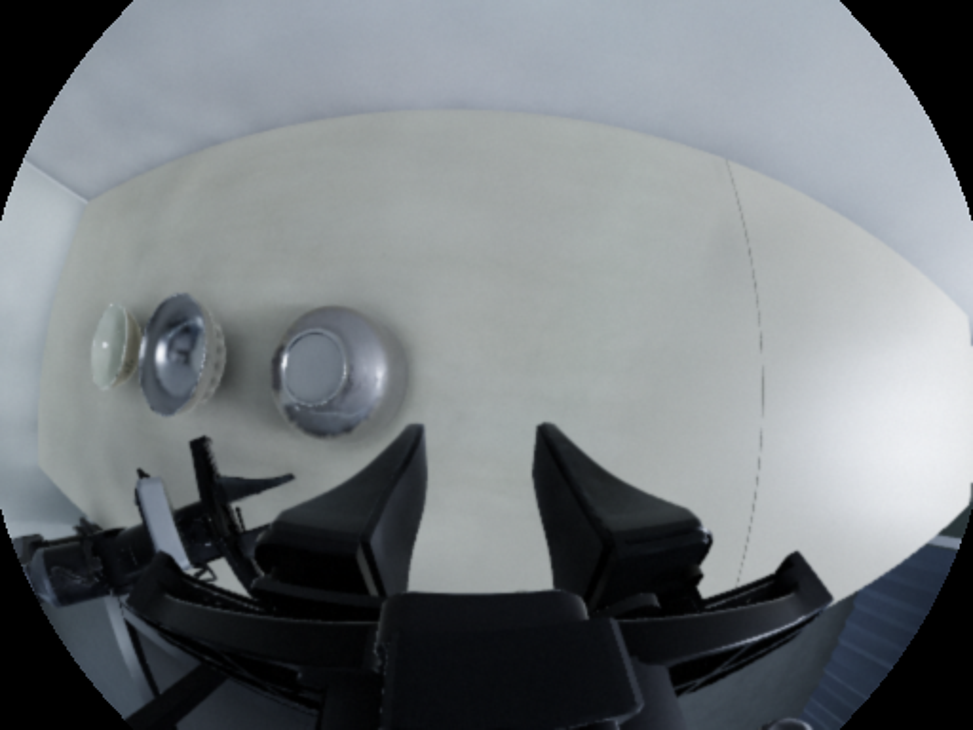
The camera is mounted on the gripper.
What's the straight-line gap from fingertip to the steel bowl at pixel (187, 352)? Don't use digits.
Four hundred twenty-six millimetres
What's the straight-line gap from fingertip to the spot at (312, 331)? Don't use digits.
Two hundred twelve millimetres
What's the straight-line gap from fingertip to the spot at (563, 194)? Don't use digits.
Three hundred thirty-six millimetres
